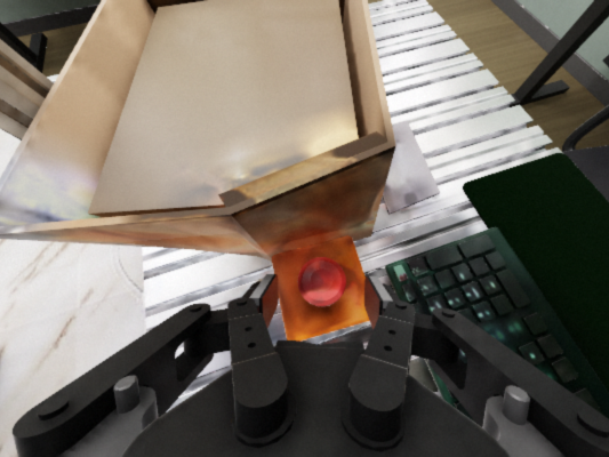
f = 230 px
Please report the distance between the lens and pixel (608, 11). (in meters)
0.826 m
I need to know which is nearer the camera, pixel (240, 307) or pixel (359, 270).
Pixel (240, 307)
Looking at this photo, what's the depth of pixel (562, 41) in meters?
0.955 m
